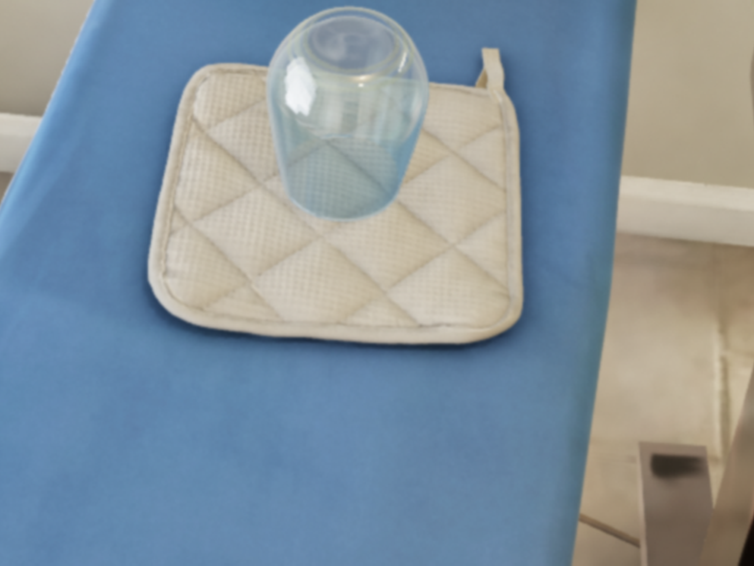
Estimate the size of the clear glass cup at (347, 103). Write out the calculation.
Physical size ≈ 12.2 cm
Endpoints: (347, 7), (347, 221)
Size in the image = 221 - 7 = 214 px
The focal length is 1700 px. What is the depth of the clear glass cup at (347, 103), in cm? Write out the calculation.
Distance = focal length * physical size / size in the image = 1700 * 12.2 / 214 = 96.9 cm
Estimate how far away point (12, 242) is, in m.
0.95
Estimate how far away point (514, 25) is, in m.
1.11
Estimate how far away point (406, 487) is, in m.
0.86
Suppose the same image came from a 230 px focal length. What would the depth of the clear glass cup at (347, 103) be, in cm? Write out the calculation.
Distance = focal length * physical size / size in the image = 230 * 12.2 / 214 = 13.1 cm
